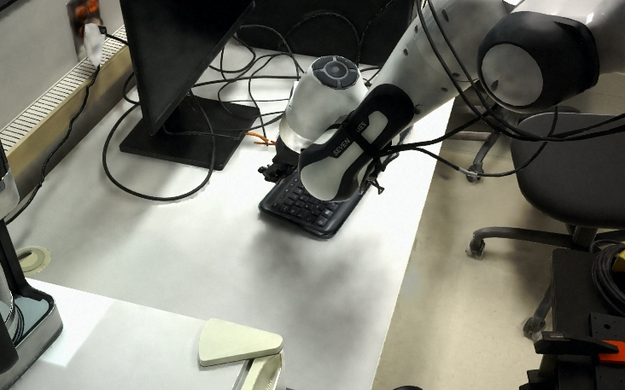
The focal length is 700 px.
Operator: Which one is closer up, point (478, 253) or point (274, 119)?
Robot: point (274, 119)
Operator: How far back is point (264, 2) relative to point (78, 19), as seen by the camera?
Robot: roughly 0.31 metres
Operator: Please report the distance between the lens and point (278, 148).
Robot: roughly 1.19 metres
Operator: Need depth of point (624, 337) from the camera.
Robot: roughly 0.94 metres
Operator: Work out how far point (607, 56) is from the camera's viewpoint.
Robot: roughly 0.66 metres
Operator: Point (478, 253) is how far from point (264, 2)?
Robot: roughly 1.05 metres
